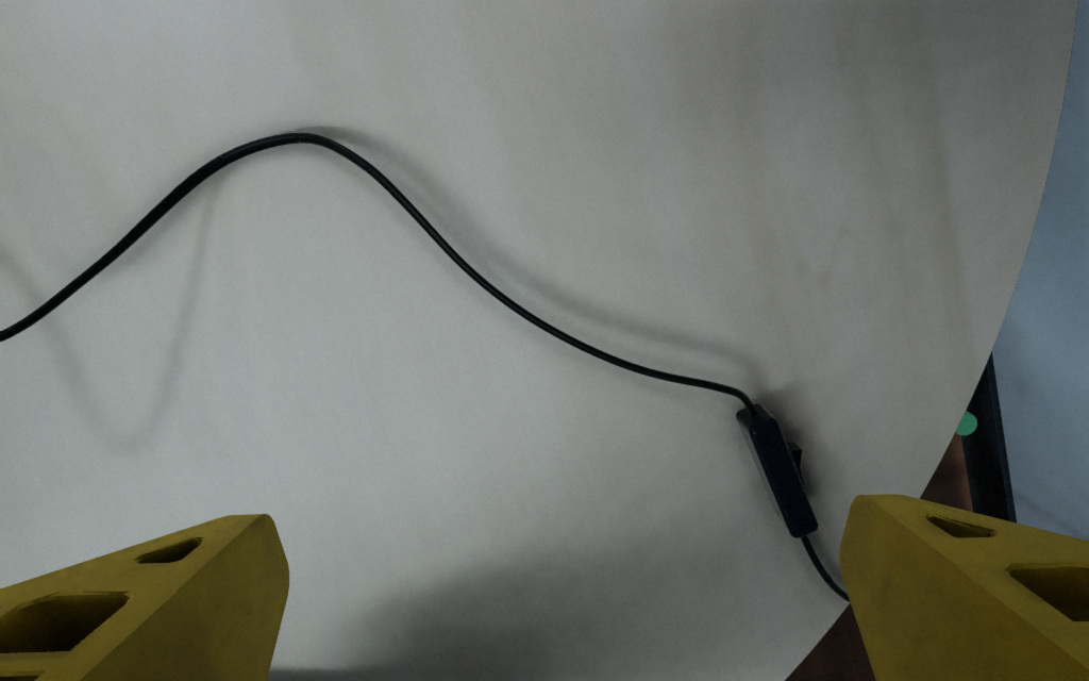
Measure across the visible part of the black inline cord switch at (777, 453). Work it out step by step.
Actual span ≈ 6.3 cm
Opposite edges: (756, 403), (810, 533)
Span in the image = √((810 − 756)² + (533 − 403)²) = 141 px
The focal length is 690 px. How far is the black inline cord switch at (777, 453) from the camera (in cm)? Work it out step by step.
Distance = focal length × actual span ÷ span in the image = 690 × 6.3 ÷ 141 = 30.8 cm
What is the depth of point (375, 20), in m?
0.285
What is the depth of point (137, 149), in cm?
29.6
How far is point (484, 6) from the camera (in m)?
0.284
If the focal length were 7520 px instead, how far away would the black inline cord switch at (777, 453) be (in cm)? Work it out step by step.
Distance = focal length × actual span ÷ span in the image = 7520 × 6.3 ÷ 141 = 336.0 cm
